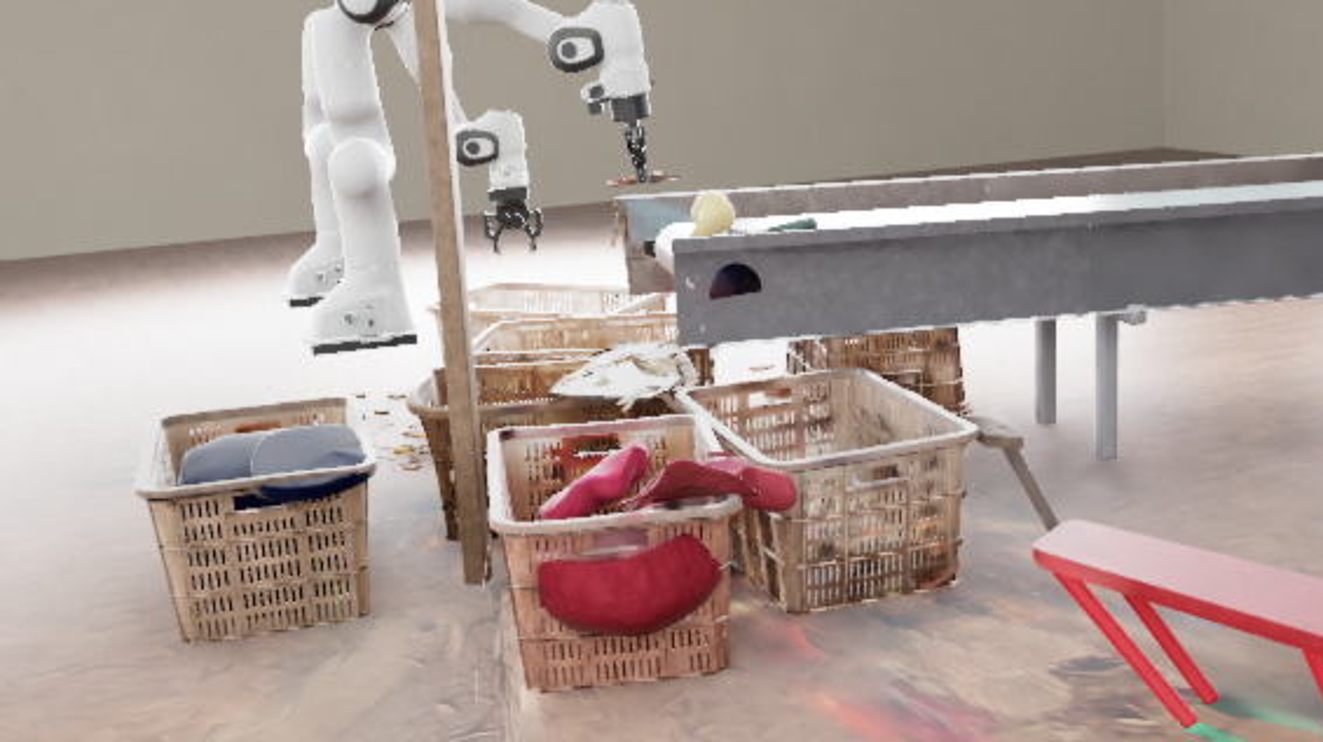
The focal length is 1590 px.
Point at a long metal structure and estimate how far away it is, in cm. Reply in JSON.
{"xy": [1178, 174], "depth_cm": 362.7}
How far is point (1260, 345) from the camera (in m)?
4.241
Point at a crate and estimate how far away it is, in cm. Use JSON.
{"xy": [609, 661], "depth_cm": 231.0}
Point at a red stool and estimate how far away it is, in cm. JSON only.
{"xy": [1176, 579], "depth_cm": 205.4}
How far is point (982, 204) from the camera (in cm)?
350.3
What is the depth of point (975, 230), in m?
2.953
